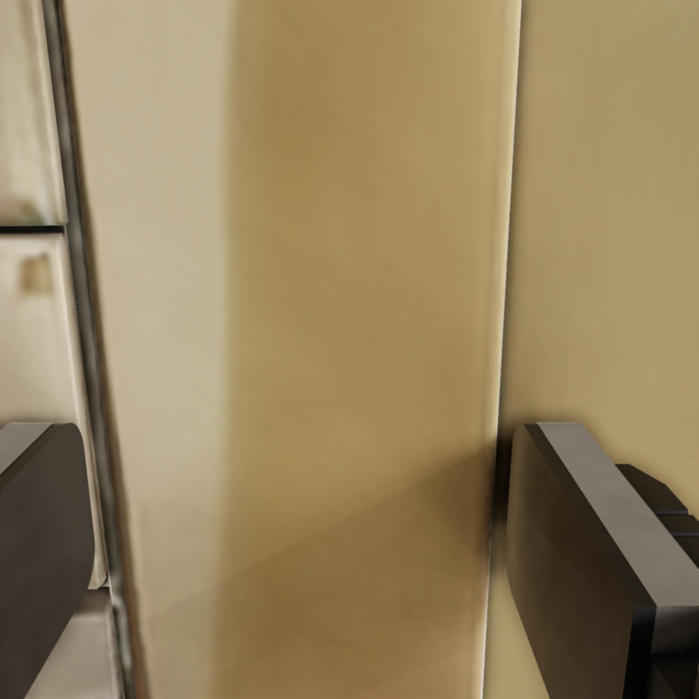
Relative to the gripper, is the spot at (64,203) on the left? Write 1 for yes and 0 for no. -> 1
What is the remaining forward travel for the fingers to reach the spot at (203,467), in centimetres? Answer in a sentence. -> The remaining forward travel before the fingers are even with the spot at (203,467) is 0.5 cm.
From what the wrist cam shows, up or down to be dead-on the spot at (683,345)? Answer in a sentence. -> In the wrist camera frame, the gripper points at the spot at (683,345) by going up.
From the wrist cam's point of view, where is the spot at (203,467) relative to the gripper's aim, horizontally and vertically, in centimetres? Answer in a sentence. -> Pointing the fingers straight at the spot at (203,467) calls for a shift of 1.2 cm left and 0.3 cm up.
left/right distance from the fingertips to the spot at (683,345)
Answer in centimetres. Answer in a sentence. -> Measured sideways from the fingers, the position of the spot at (683,345) is 4.6 cm right.
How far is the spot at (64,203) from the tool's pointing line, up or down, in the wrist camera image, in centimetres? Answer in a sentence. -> The gripper's vertical error to the spot at (64,203), expressed in its own frame, is 3.5 cm up.
